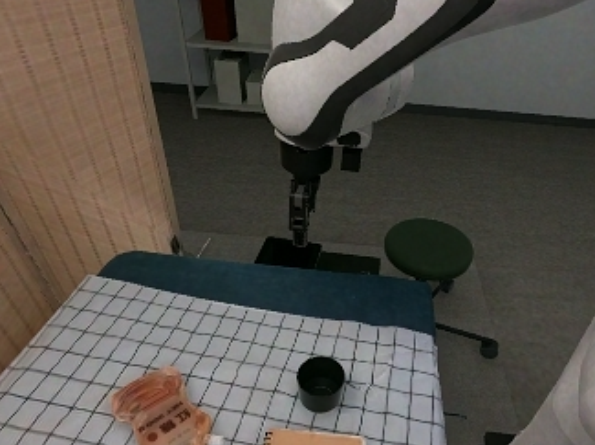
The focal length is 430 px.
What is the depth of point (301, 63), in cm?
38.4
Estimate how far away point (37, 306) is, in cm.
110.6
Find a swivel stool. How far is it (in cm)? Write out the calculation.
Pixel: (403, 242)
Opposite edges: (396, 223), (461, 275)
Size in the image = √((461 - 396)² + (275 - 223)²) = 83 px
Physical size ≈ 30.6 cm
Distance = focal length · physical size / size in the image = 430 · 30.6 / 83 = 158.5 cm
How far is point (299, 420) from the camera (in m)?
0.69
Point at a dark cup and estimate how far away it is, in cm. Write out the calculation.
Pixel: (323, 381)
Opposite edges: (314, 411), (324, 357)
Size in the image = √((324 - 314)² + (411 - 357)²) = 55 px
Physical size ≈ 8.6 cm
Distance = focal length · physical size / size in the image = 430 · 8.6 / 55 = 67.2 cm
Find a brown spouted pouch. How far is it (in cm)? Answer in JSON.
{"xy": [152, 401], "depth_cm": 66.8}
